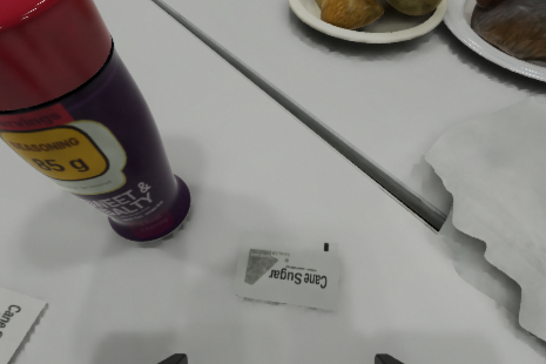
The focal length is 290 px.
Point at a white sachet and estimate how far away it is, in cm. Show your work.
Pixel: (260, 276)
Edges: (238, 262), (339, 277)
Size in the image = √((339 − 238)² + (277 − 262)²) = 102 px
Physical size ≈ 5.6 cm
Depth = focal length × physical size ÷ size in the image = 290 × 5.6 ÷ 102 = 15.9 cm
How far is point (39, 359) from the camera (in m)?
0.140
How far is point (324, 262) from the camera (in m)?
0.161
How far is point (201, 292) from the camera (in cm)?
15.6
